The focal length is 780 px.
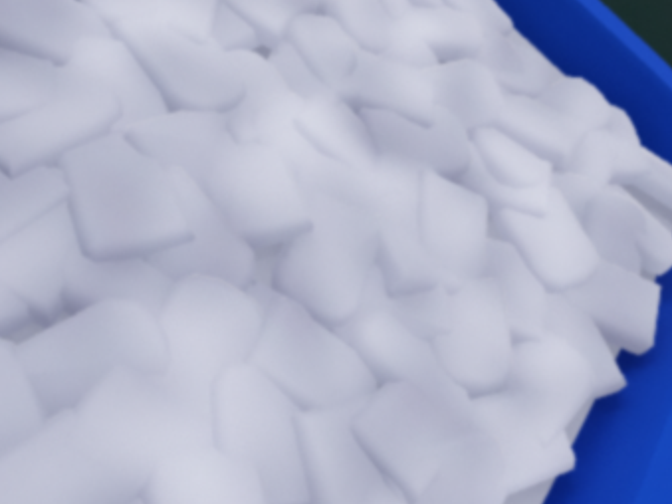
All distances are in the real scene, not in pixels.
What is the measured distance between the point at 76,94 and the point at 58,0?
0.087 ft

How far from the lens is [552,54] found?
0.873ft

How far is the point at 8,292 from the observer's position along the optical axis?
150mm

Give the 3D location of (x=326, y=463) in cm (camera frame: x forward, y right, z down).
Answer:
(15.2, -0.2, 4.1)

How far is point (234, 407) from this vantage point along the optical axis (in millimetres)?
151

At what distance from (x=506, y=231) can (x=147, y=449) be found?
0.11m

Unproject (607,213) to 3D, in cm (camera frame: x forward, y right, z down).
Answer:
(21.8, 7.8, -1.1)

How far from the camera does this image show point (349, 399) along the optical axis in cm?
16.4

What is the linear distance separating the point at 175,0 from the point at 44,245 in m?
0.07

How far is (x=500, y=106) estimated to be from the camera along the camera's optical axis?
0.23m

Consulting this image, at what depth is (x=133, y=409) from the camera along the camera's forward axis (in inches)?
5.70

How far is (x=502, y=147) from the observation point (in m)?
0.22

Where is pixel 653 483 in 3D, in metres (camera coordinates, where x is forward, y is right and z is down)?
(0.171, 0.072, 0.052)

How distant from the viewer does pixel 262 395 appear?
0.15 meters

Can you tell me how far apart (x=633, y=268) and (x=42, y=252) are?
154 millimetres

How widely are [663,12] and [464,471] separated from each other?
0.43 metres

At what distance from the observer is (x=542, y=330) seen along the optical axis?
0.641ft
